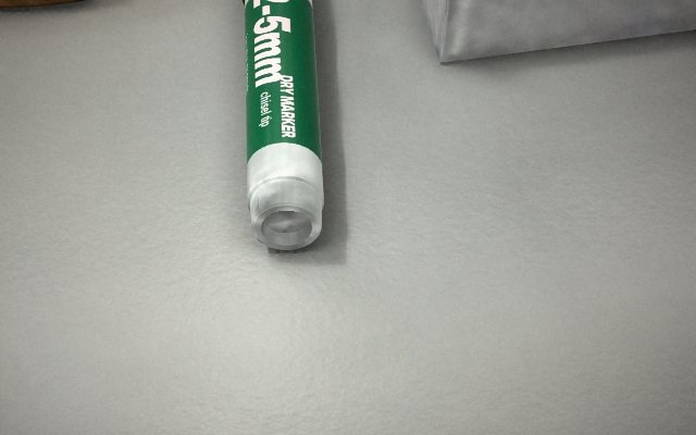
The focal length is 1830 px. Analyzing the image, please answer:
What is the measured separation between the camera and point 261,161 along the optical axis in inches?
17.89

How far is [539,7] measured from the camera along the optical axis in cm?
50.8

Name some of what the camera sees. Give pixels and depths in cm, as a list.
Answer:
- green marker (286, 195): 44.4 cm

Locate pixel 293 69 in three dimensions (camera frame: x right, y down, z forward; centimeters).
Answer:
(-1.4, -3.9, 47.8)

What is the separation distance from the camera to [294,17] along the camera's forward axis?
0.494 meters

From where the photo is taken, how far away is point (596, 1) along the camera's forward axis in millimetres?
512

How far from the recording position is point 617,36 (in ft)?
1.715

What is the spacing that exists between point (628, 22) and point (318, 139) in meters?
0.108

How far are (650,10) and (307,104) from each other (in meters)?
0.112

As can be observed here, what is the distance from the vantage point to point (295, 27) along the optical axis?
1.611 feet

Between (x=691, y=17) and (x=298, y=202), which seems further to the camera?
(x=691, y=17)

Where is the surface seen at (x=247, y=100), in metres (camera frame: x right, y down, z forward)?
(-0.026, -0.030, 0.478)

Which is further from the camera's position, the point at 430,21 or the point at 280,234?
the point at 430,21

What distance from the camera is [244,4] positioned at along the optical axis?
0.518 m

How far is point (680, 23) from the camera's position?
0.526 m

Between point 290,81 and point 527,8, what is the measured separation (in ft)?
0.248
